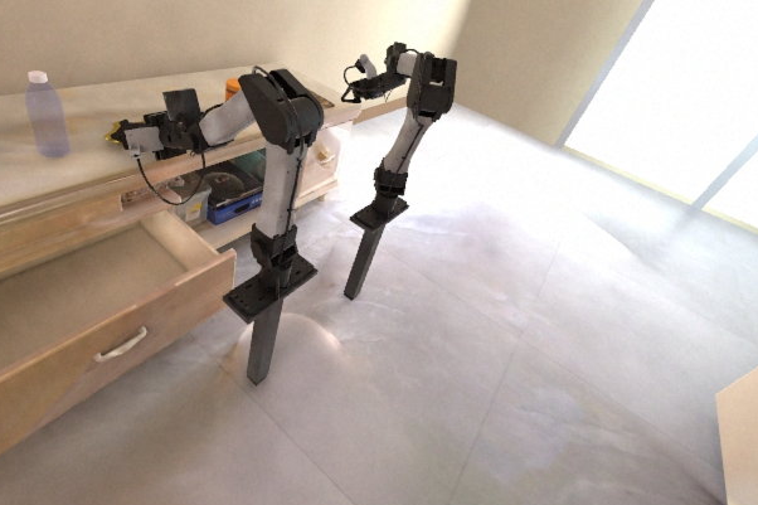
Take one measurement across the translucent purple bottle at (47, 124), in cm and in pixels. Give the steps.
Real size ≈ 16.4 cm
Edges: (39, 83), (55, 158)
Size in pixels = √((55 - 39)² + (158 - 83)²) = 77 px
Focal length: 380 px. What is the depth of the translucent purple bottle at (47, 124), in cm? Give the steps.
Distance = focal length · real size / size in pixels = 380 · 16.4 / 77 = 80.9 cm
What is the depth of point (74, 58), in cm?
112.3
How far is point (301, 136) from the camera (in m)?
0.556
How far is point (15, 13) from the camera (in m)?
0.971
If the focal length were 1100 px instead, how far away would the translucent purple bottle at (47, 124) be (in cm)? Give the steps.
Distance = focal length · real size / size in pixels = 1100 · 16.4 / 77 = 234.3 cm
